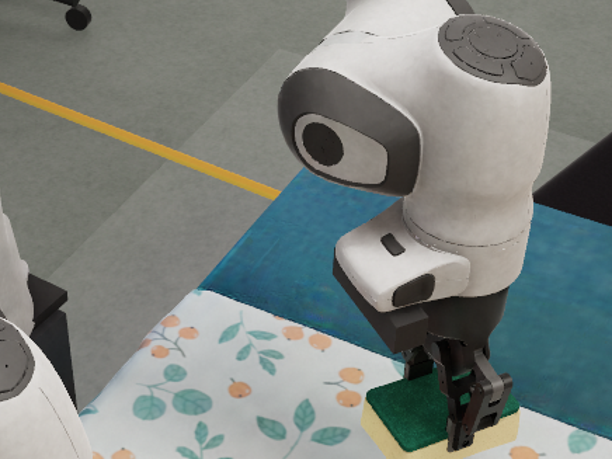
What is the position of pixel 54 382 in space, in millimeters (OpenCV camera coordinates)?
(-122, 74, 639)

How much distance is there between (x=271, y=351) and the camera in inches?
48.28

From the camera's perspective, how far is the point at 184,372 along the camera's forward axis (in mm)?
1202

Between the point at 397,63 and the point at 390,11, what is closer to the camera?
the point at 397,63

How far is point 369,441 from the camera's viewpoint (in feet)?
3.75

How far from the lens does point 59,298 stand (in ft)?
4.13

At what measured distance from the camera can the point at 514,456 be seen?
1.14 meters

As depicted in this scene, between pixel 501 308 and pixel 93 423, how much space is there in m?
0.40

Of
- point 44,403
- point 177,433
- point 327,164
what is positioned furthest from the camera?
point 177,433

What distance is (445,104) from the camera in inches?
32.33

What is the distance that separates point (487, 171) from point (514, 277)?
0.11 meters

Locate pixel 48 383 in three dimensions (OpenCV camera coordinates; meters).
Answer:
(-0.123, 0.074, 0.632)

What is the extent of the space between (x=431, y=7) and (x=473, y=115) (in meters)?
0.14

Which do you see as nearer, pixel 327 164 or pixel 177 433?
pixel 327 164

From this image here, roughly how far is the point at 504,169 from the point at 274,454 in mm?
403

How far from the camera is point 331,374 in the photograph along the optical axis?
1.21 metres

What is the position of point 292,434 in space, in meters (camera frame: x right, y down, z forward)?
(-0.012, 0.178, 1.148)

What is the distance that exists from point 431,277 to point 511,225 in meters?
0.06

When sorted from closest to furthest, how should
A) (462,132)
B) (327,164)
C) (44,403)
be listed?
1. (44,403)
2. (462,132)
3. (327,164)

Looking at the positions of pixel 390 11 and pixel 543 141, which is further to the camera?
pixel 390 11

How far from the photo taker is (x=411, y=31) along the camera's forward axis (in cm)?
89.8

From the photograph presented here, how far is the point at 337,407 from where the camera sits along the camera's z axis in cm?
117.4

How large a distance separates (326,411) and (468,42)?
0.45 m
